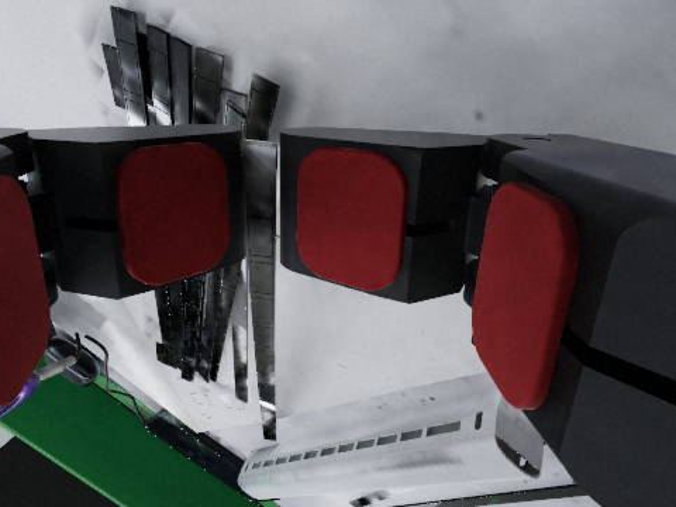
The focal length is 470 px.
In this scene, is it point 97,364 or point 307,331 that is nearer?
point 307,331

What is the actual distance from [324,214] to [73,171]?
0.059 m

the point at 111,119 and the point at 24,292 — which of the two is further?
the point at 111,119

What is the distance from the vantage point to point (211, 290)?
0.255 metres

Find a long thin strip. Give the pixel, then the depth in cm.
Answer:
(258, 131), 16.9 cm

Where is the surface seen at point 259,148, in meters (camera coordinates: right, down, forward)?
(-0.021, -0.029, 0.125)

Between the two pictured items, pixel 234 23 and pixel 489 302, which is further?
pixel 234 23

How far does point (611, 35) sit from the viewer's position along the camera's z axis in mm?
120

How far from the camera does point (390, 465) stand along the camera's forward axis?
28.6 centimetres

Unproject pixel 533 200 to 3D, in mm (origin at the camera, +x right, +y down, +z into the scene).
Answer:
(29, -8, 71)

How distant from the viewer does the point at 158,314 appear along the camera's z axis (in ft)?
0.985

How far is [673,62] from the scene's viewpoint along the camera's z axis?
0.120 metres

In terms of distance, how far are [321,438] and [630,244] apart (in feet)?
1.138

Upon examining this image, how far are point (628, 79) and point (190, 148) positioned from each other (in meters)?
0.113

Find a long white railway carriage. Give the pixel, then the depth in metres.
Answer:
(371, 458), 0.299 metres

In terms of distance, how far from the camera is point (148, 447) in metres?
0.609

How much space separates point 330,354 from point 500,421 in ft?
0.304

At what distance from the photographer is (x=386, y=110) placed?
15.3 cm

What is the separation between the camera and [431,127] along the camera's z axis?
0.498ft
